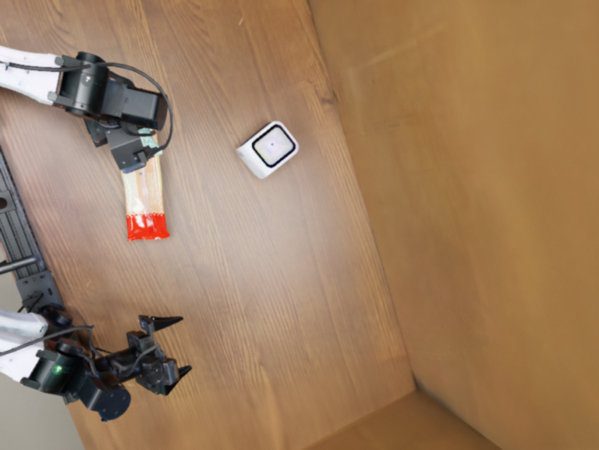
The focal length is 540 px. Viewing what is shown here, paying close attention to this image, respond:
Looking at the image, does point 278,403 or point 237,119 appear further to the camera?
point 278,403

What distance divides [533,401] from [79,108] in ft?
2.896

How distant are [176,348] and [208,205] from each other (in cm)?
34.0

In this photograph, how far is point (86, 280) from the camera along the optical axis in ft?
3.910

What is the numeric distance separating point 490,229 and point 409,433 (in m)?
0.626

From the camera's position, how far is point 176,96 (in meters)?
1.217

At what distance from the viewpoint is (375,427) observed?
1.359 metres

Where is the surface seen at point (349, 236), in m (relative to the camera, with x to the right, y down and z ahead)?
(0.125, 0.029, 1.370)

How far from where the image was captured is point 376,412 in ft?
4.672

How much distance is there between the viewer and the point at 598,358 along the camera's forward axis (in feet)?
2.509

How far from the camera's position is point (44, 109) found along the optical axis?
1.139m

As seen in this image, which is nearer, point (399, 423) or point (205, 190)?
point (205, 190)

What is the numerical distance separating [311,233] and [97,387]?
24.88 inches

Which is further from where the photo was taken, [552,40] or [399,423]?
[399,423]

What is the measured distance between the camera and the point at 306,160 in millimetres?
1320

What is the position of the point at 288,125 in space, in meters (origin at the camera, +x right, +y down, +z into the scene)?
(-0.027, -0.238, 1.299)

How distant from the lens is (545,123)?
27.52 inches

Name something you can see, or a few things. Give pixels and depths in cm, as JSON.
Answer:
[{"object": "rounded white box", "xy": [264, 155], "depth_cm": 123.3}]
